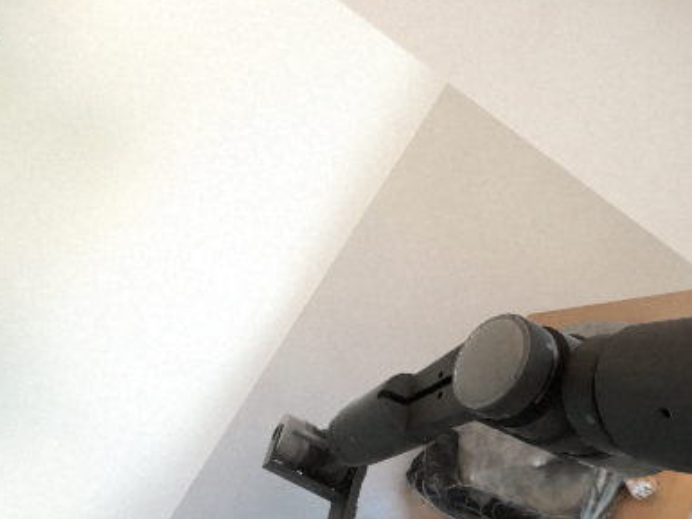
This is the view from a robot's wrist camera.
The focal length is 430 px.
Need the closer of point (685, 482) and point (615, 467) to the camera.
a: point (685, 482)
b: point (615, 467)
b
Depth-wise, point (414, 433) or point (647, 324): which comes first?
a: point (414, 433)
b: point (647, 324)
b
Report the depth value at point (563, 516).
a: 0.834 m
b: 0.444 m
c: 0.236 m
a
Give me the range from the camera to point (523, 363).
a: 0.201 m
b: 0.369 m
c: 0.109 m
b
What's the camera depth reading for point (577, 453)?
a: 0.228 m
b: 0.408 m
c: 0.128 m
b
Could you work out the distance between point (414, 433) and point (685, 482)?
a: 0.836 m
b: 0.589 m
b
